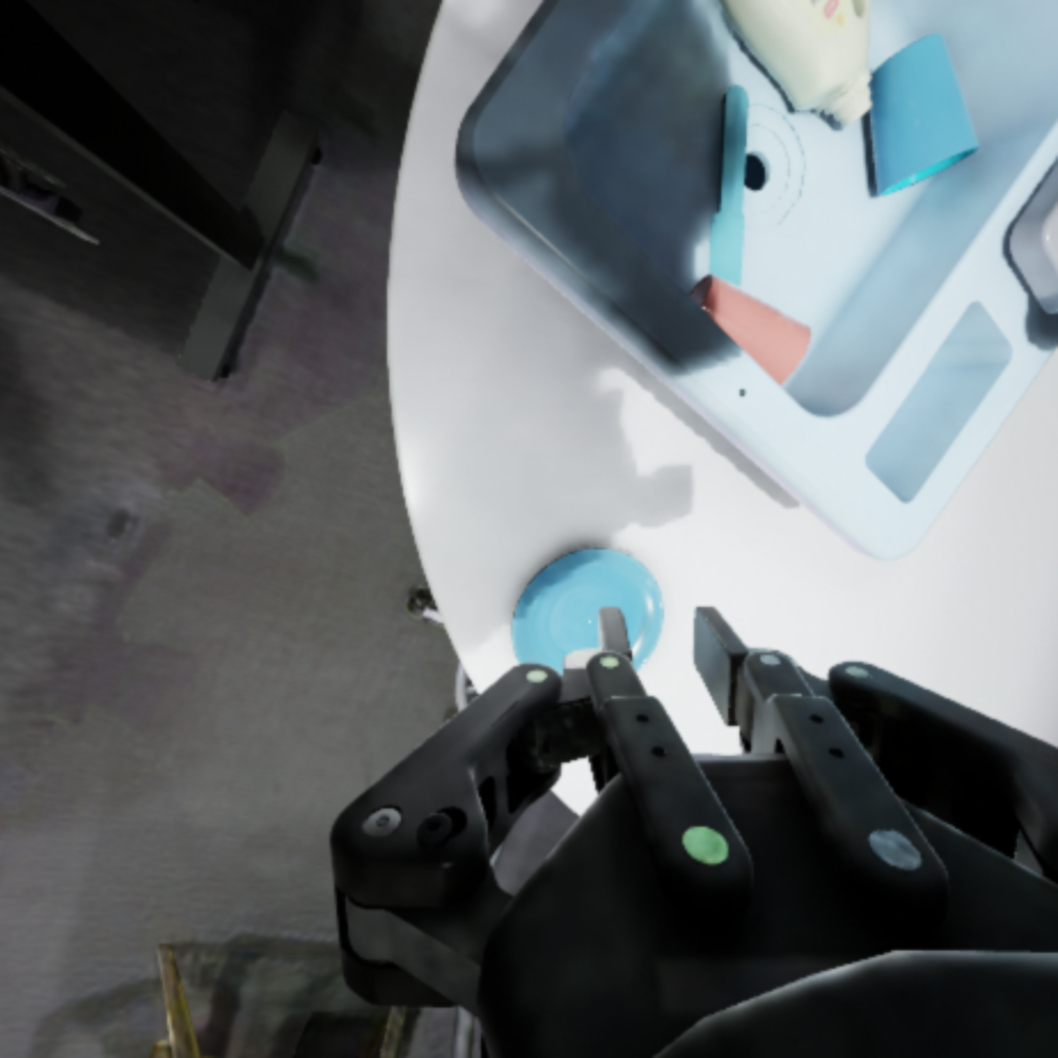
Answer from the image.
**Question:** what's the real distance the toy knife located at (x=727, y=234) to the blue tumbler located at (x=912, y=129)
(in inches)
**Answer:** Best guess: 4 in.

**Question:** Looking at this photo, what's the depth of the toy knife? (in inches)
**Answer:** Maybe 9 in.

